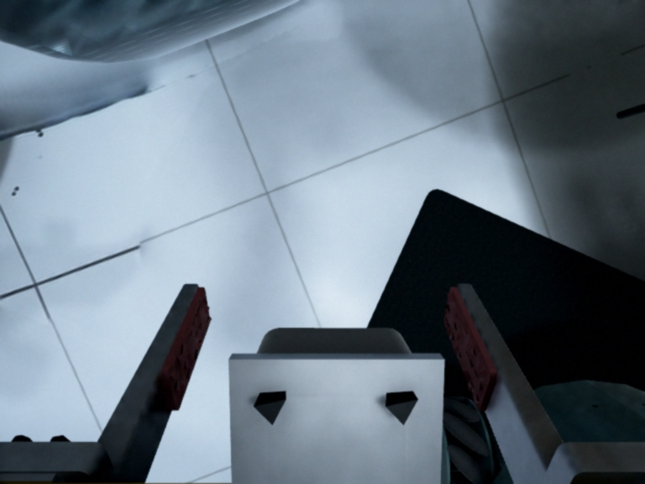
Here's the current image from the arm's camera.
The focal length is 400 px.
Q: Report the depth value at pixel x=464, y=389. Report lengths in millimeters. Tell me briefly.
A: Depth: 667 mm.
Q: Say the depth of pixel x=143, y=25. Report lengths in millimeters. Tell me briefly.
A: Depth: 406 mm.
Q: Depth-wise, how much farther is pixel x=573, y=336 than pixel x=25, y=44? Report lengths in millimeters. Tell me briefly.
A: It's 295 mm deeper.
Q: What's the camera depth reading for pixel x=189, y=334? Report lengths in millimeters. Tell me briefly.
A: 127 mm from the camera.
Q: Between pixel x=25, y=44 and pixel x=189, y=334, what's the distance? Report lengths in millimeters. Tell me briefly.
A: Approximately 393 mm.
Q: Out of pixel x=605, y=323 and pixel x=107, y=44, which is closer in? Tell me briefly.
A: Should be pixel x=107, y=44.
